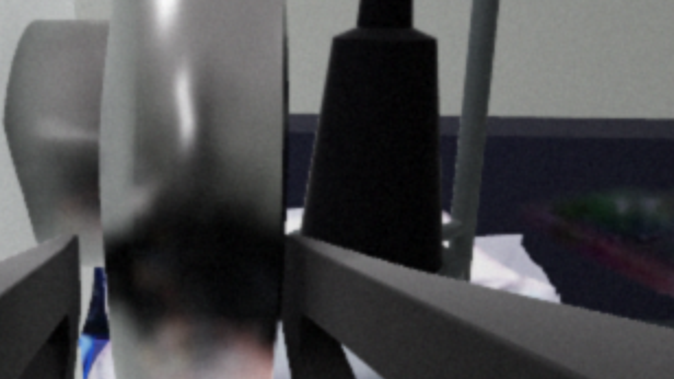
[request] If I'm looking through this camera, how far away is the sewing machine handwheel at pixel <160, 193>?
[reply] 8.5 cm.
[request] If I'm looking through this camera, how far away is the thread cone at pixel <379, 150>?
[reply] 31.0 cm.
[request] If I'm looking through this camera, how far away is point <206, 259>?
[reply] 8.7 cm.
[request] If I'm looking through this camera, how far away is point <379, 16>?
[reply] 30.9 cm.
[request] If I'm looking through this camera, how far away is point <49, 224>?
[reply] 12.3 cm.
